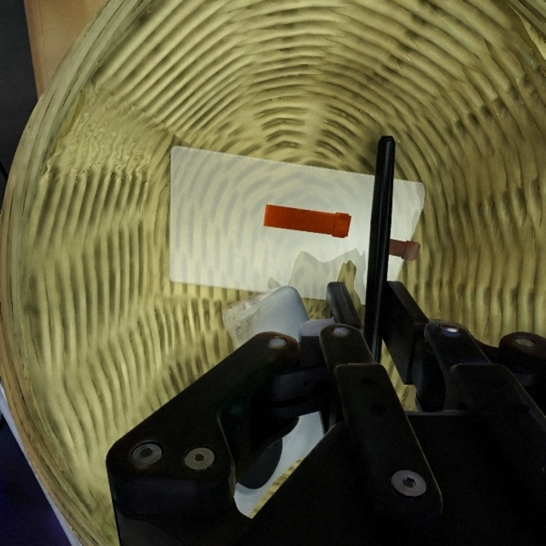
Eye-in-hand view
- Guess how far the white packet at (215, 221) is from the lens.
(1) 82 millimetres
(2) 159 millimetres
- (2)
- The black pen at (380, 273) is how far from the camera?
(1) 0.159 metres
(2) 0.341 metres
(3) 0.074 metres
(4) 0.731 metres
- (1)
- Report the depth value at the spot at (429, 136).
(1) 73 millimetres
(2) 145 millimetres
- (2)
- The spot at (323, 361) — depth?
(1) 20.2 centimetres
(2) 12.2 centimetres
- (2)
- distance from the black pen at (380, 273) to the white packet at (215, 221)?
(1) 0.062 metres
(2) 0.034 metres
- (1)
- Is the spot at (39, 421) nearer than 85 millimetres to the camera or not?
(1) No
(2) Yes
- (1)
